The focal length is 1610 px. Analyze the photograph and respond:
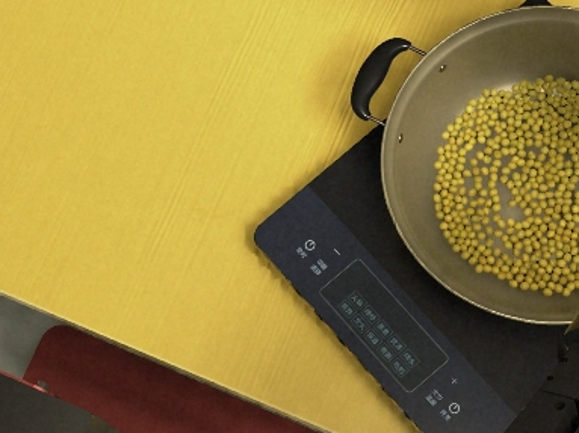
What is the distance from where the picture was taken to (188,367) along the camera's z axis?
4.633ft

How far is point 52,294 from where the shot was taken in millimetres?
1436

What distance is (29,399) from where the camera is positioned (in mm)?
876

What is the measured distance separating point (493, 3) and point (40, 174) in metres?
0.442

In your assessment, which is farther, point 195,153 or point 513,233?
point 195,153

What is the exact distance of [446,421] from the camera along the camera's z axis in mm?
1336

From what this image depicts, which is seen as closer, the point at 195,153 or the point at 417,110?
the point at 417,110

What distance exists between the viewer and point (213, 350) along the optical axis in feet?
4.640

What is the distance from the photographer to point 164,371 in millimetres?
2129

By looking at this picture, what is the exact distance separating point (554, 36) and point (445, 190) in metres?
0.158

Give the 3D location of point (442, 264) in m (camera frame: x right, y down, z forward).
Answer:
(0.127, 0.040, 1.346)

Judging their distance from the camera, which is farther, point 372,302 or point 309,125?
point 309,125

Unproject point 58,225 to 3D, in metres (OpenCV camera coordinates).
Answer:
(-0.209, 0.008, 1.452)

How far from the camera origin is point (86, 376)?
2.135m

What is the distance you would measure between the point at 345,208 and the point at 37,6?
0.364m

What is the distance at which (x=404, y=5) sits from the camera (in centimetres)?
148.4

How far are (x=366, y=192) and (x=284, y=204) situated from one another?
0.071 m
